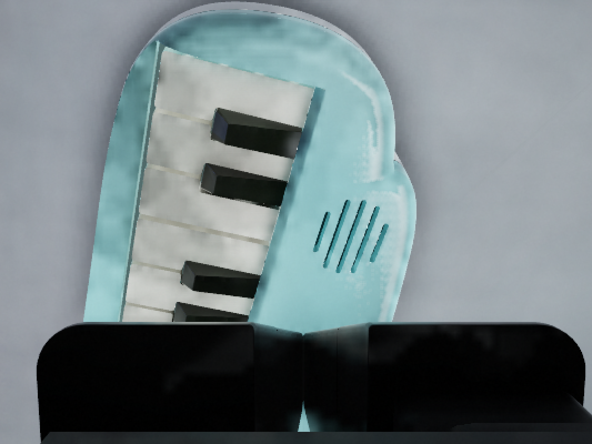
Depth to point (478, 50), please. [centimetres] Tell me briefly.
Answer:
The depth is 15.5 cm.
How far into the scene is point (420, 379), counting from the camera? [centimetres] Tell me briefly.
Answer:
Close to 7.7 cm.
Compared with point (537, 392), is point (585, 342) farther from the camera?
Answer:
yes
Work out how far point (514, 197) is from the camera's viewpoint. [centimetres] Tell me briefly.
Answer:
I'd estimate 17.8 cm.
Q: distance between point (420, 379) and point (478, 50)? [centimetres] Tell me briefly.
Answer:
About 10.7 cm.
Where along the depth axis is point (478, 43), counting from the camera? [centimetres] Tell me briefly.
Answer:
I'd say 15.4 cm.
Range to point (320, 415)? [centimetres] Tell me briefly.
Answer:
Looks like 11.4 cm.
